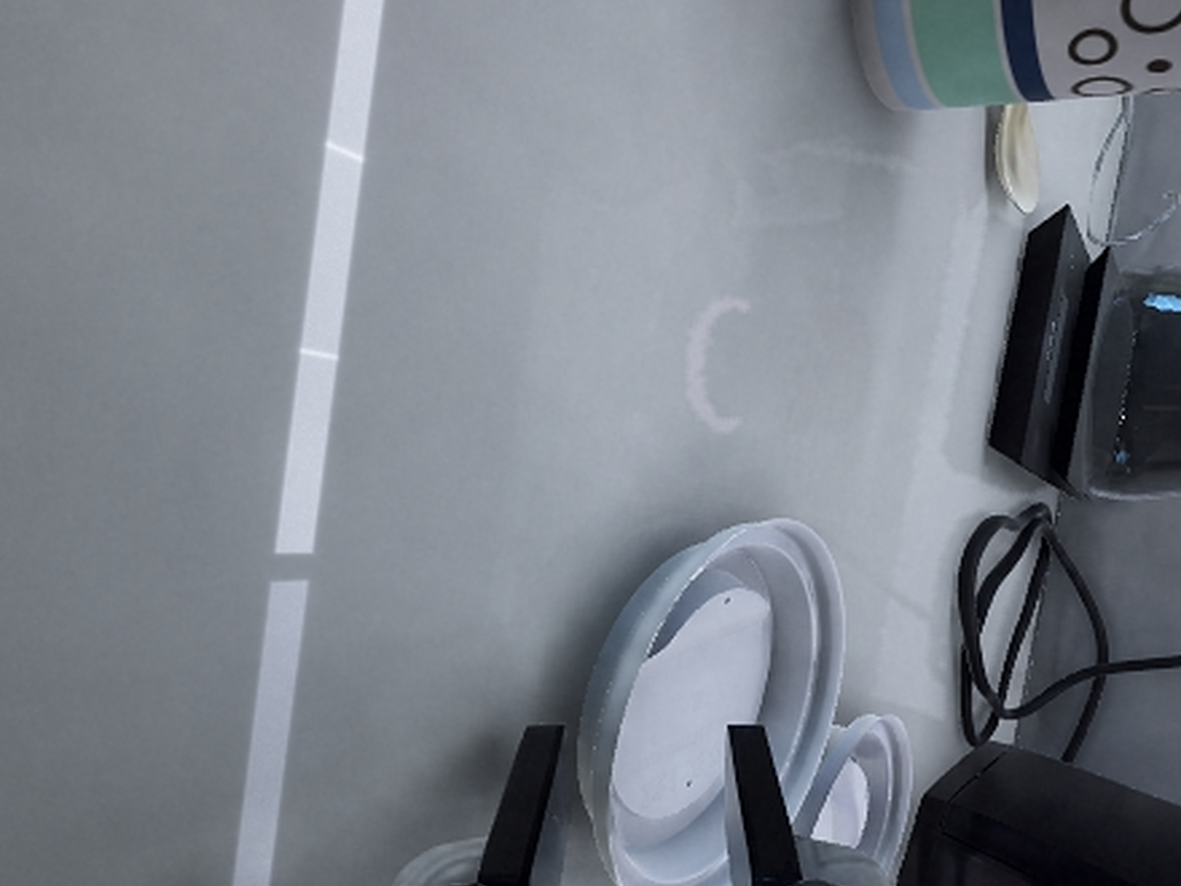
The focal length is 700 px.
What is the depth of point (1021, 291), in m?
0.33
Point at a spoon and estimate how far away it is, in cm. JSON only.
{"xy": [1013, 173], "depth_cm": 29.0}
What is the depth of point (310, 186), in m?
0.09
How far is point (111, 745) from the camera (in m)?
0.08
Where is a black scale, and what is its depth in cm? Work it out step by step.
Pixel: (1029, 430)
Opposite edges: (1046, 480), (1062, 207)
Span in pixels = √((1062 − 1046)² + (480 − 207)²) = 273 px
True span ≈ 13.0 cm
Distance from the camera = focal length × true span / span in pixels = 700 × 13.0 / 273 = 33.3 cm
